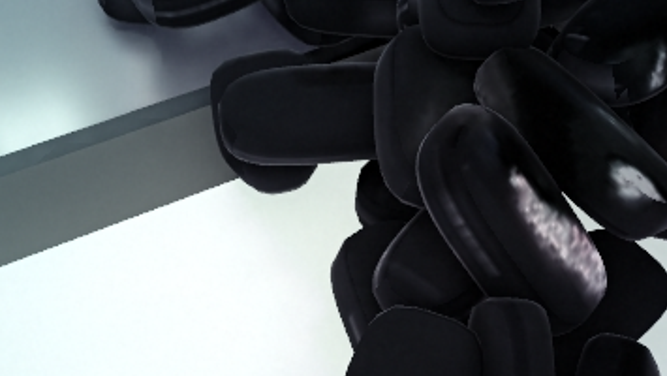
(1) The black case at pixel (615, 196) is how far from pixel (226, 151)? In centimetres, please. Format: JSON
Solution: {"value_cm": 28.6}
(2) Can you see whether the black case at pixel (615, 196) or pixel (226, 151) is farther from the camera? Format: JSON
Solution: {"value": "pixel (226, 151)"}
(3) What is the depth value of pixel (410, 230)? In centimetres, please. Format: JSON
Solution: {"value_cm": 78.0}
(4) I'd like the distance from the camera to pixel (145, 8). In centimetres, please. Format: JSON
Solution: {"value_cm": 95.6}
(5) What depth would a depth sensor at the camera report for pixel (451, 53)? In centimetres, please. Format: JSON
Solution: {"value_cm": 79.6}
